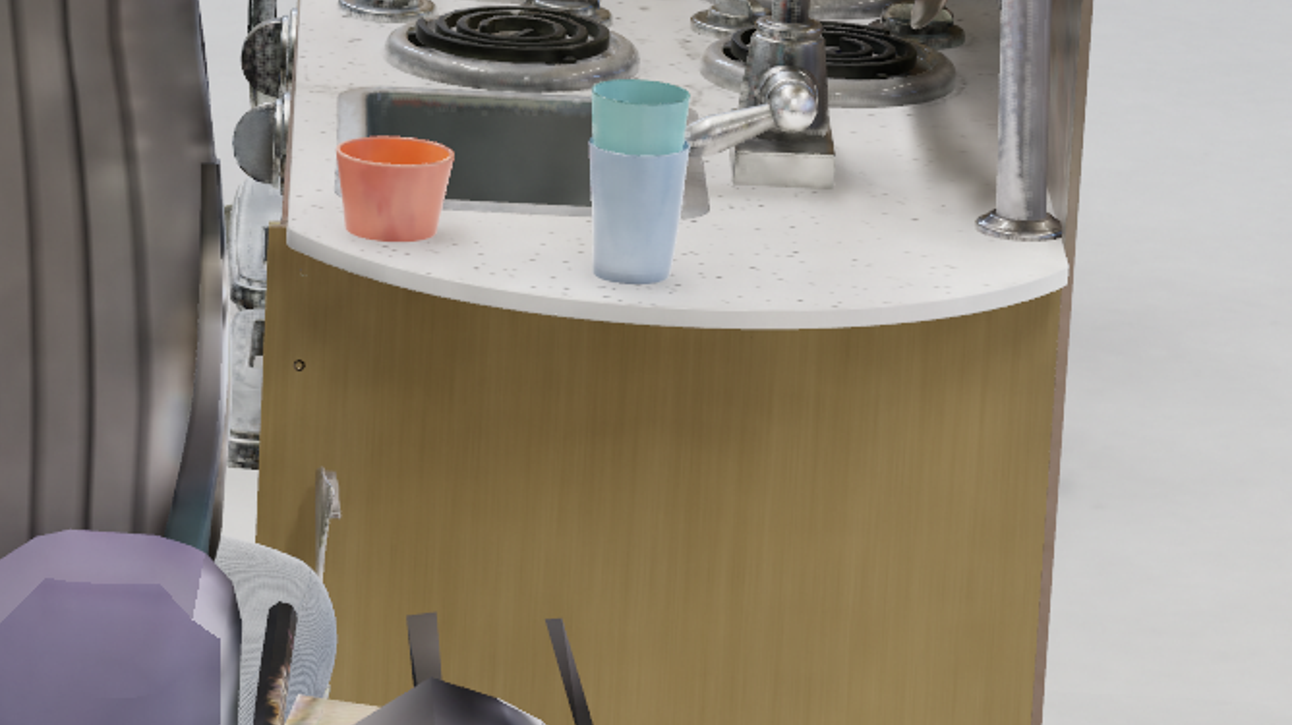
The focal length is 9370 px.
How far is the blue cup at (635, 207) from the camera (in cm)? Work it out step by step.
Real span ≈ 6.5 cm
Edge pixels: (631, 284), (639, 156)
Span in the image = √((639 − 631)² + (284 − 156)²) = 128 px
Distance = focal length × real span / span in the image = 9370 × 6.5 / 128 = 475.8 cm
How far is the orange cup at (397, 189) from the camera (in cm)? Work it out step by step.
Real span ≈ 5.1 cm
Edge pixels: (340, 189), (446, 189)
Span in the image = 446 − 340 = 106 px
Distance = focal length × real span / span in the image = 9370 × 5.1 / 106 = 450.8 cm
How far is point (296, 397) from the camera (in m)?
4.647
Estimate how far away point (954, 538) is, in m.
4.676
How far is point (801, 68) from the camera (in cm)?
474.1
